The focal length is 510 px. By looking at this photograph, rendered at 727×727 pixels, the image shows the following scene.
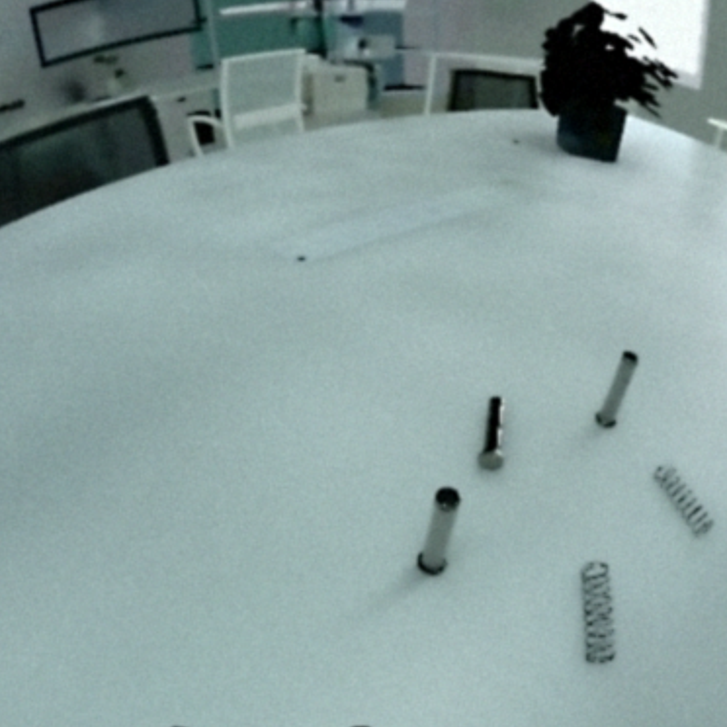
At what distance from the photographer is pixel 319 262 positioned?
0.525 m

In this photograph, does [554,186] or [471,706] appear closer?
[471,706]

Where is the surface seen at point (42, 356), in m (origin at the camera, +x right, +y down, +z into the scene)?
(-0.294, -0.016, 0.407)

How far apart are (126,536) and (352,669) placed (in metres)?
0.151

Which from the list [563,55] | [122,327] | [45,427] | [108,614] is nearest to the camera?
[108,614]

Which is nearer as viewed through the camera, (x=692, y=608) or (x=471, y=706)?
(x=471, y=706)

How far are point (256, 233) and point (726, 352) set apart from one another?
53.2cm

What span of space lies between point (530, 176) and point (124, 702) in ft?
2.927

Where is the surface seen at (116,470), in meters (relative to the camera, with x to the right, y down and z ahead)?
(-0.161, 0.066, 0.300)

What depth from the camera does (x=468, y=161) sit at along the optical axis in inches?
34.31

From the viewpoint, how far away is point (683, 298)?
19.87 inches

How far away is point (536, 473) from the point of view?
30.3 centimetres

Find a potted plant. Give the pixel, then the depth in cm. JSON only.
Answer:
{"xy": [587, 77], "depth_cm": 82.2}

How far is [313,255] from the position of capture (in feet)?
1.760

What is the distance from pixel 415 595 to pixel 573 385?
0.708 feet

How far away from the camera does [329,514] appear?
0.277m

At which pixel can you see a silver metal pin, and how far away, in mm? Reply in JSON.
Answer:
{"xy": [450, 501], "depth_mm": 215}

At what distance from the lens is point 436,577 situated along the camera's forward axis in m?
0.246

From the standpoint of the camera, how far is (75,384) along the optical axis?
1.223 feet
